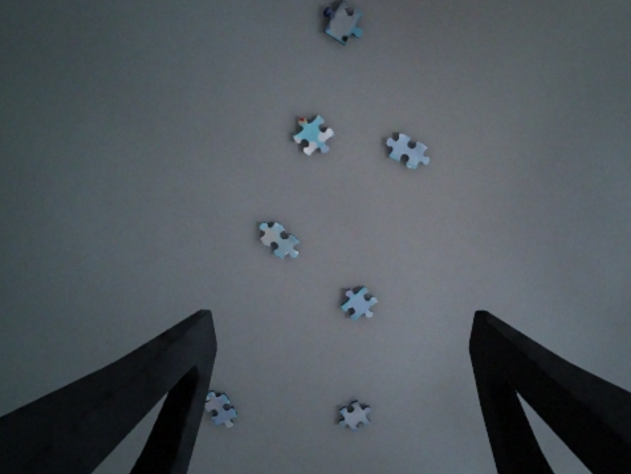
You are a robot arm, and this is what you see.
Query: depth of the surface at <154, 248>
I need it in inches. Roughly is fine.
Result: 10
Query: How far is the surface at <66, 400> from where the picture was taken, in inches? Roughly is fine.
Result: 3
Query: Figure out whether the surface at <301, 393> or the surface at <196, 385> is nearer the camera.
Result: surface at <196, 385>
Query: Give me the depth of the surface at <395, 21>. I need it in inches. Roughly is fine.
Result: 9
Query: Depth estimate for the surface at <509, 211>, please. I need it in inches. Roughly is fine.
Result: 10
